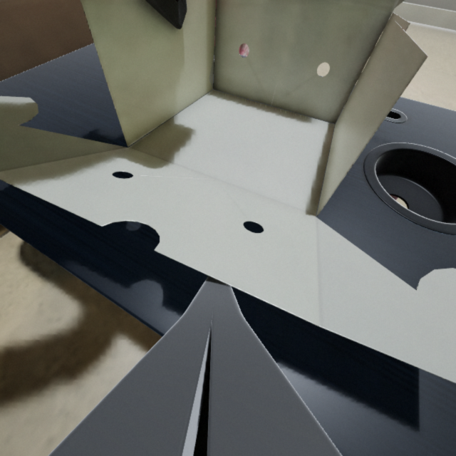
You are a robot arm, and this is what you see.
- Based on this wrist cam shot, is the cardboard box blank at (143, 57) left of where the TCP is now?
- yes
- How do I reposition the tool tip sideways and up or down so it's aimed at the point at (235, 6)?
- To center the point at (235, 6) on the tool axis, the gripper moves 1.0 cm right and 13.8 cm up.
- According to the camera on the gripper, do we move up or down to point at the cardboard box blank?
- For the fingers to point right at the cardboard box blank, the wrist-cam view says move up.
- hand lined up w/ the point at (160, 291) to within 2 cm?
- no
